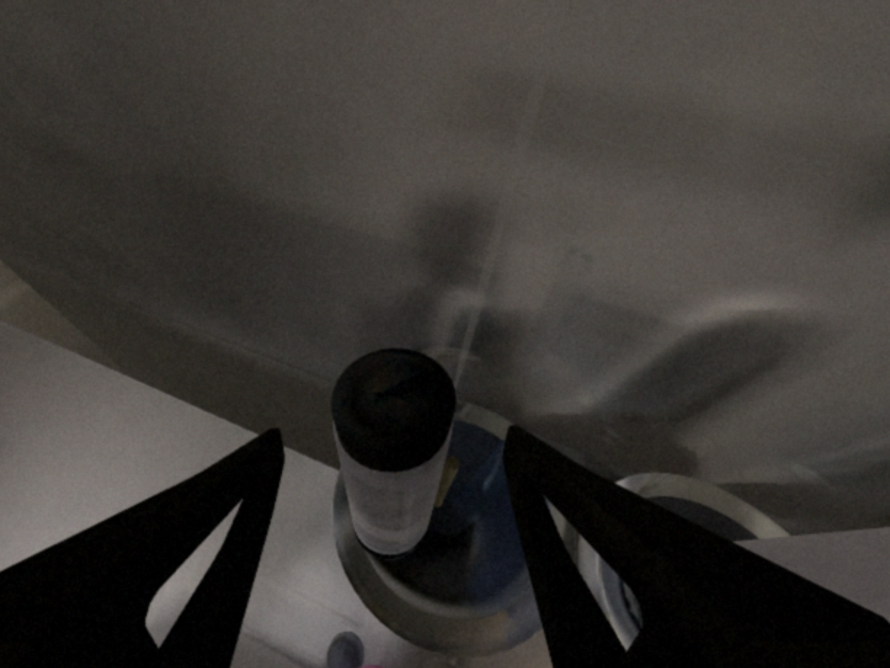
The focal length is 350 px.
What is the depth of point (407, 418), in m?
0.10
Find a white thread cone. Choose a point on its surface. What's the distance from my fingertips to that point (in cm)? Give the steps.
Where the fingertips would meet: pixel (393, 443), depth ≈ 11.6 cm
White thread cone: pixel (389, 508), depth ≈ 12.0 cm
Ahead = object depth - fingertip depth = 12.0 - 11.6 = 0.4 cm
Right of the fingertips ≈ -0.2 cm
Down from the fingertips ≈ 2.4 cm
Total distance = sqrt(ahead^2 + right^2 + down^2) = sqrt(0.4^2 + (-0.2)^2 + 2.4^2) = 2.4 cm
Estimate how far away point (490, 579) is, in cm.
18.3
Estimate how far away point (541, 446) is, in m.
0.09
